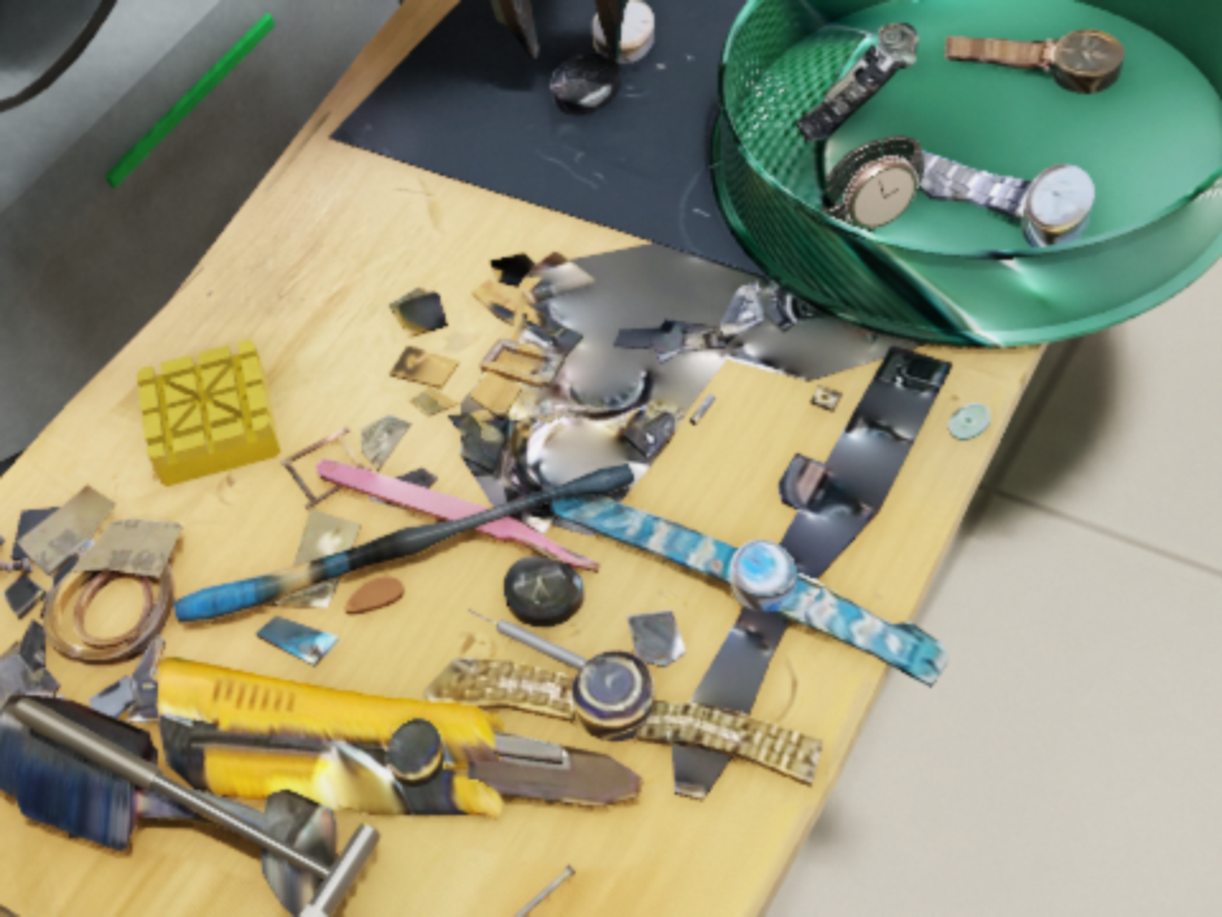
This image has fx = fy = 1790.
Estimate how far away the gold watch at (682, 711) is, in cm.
73.9
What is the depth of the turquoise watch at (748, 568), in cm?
77.5
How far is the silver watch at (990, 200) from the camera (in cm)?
85.2
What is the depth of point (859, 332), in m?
0.841
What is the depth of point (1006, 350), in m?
0.825
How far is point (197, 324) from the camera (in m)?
0.902
